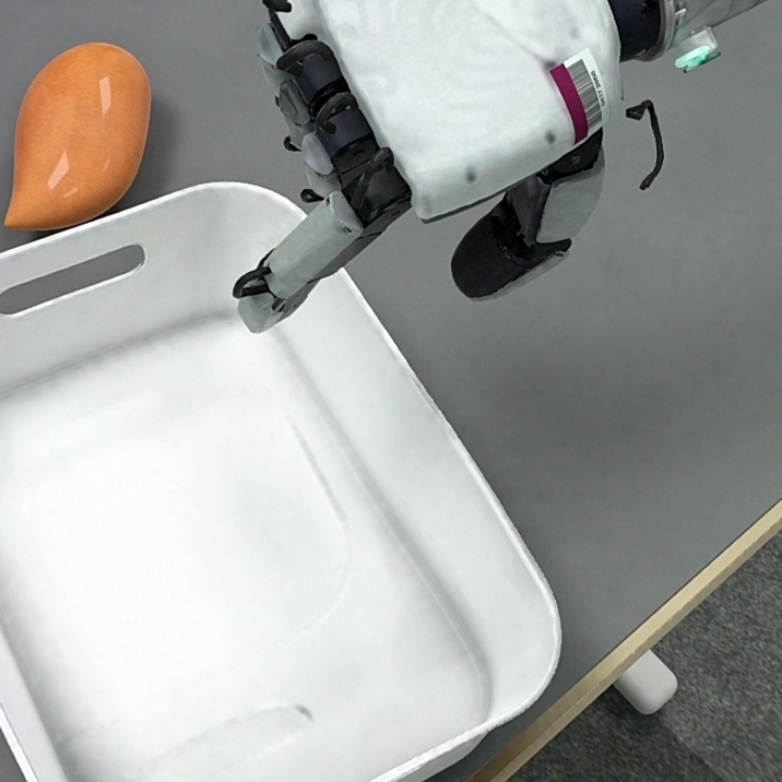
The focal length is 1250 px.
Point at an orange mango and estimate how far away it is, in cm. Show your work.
Location: (76, 161)
Edge pixels: (16, 130), (143, 146)
Span in the image = √((143 - 16)² + (146 - 130)²) = 128 px
True span ≈ 6.4 cm
Distance = focal length × true span / span in the image = 1250 × 6.4 / 128 = 62.5 cm
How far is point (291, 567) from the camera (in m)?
0.586
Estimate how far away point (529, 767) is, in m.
1.354
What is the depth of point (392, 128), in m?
0.387
